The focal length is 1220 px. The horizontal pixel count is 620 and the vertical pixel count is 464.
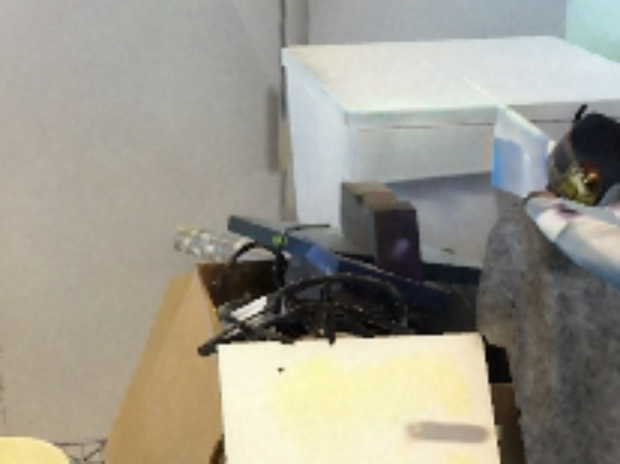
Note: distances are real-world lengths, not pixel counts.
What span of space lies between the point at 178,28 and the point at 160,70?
6.6 cm

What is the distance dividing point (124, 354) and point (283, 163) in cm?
39.3

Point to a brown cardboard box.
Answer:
(148, 450)

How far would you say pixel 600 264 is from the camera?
2.930 feet

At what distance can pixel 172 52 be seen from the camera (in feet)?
5.774

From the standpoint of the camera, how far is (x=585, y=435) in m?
0.851

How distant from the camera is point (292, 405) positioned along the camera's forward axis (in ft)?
2.873

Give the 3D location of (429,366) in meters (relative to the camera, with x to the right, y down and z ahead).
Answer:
(0.088, 0.100, 0.904)

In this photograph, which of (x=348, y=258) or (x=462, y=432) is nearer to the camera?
(x=462, y=432)

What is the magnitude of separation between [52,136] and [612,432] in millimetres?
1131

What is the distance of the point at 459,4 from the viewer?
1793mm

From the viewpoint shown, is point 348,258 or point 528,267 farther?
point 348,258

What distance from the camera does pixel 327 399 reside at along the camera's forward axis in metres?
0.882

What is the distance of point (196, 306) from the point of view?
1.125 meters

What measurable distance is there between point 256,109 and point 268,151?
66mm

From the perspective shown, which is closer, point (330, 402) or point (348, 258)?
point (330, 402)

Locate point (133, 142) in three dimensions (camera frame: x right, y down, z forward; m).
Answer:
(-0.261, -0.132, 1.793)

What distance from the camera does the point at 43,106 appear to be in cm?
175.9
